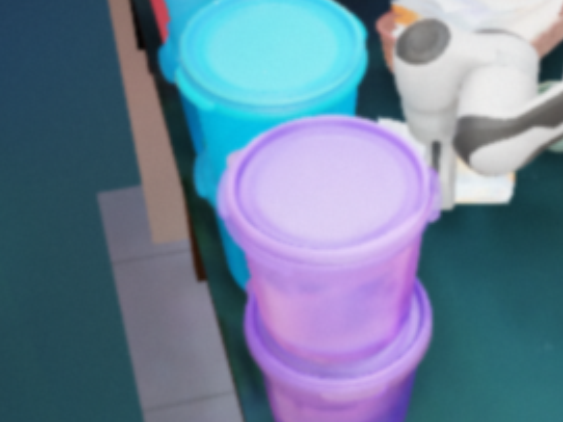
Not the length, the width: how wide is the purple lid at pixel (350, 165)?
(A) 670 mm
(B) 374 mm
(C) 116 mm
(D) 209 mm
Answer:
D
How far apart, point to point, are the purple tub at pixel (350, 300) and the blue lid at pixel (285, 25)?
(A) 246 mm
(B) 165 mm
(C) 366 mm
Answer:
C
